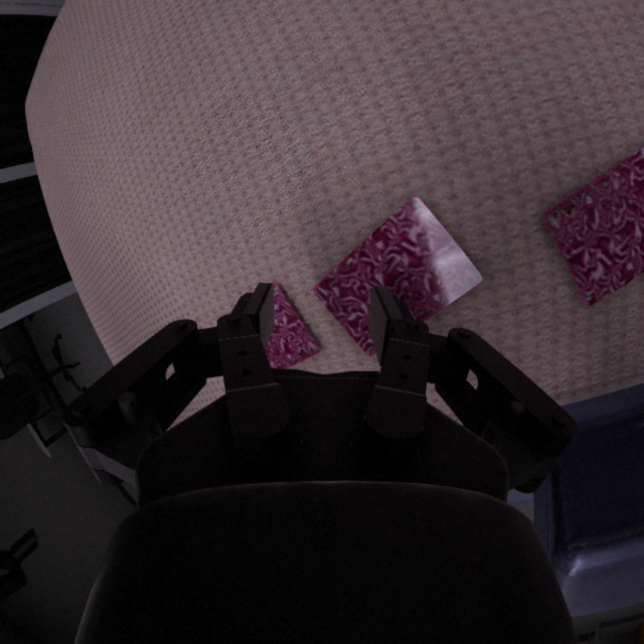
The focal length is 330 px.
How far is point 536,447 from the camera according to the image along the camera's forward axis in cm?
6.8

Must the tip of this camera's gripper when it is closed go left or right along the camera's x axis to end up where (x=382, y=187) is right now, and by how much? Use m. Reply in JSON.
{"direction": "right", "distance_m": 0.033}

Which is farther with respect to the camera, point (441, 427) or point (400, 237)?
point (400, 237)

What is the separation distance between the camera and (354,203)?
0.568ft

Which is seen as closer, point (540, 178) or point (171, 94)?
point (540, 178)

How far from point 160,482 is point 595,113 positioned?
8.54 inches

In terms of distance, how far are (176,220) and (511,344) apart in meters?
0.254

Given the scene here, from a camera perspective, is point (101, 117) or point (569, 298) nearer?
point (569, 298)

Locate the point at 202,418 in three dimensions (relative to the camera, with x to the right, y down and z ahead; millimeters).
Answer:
(-28, 22, 70)

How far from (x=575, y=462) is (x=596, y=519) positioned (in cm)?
8.6

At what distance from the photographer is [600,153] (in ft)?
0.340

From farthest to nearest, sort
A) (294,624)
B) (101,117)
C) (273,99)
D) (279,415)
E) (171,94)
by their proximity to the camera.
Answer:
1. (101,117)
2. (171,94)
3. (273,99)
4. (279,415)
5. (294,624)

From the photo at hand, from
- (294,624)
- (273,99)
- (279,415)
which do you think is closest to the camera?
(294,624)

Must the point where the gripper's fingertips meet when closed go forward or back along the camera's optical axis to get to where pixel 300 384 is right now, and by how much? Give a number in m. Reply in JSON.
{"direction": "back", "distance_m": 0.070}

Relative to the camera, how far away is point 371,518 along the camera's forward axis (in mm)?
25

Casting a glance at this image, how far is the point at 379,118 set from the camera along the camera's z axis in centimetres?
14.7

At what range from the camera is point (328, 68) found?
0.472ft

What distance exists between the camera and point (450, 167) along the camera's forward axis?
0.143 meters

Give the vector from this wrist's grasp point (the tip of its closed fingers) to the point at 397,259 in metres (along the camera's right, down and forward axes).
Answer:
(0.041, -0.027, 0.018)

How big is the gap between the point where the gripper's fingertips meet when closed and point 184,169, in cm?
15.9

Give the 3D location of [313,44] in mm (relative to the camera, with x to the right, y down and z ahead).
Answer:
(-5, -159, 139)

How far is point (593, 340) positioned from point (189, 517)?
20.3cm

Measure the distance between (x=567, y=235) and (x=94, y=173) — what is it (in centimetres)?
40.4

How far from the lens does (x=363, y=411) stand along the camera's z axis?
2.96 inches

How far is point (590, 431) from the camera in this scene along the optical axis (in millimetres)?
289

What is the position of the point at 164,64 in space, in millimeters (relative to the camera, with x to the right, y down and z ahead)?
(-124, -202, 179)

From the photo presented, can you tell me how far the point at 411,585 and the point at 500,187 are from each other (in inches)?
6.61
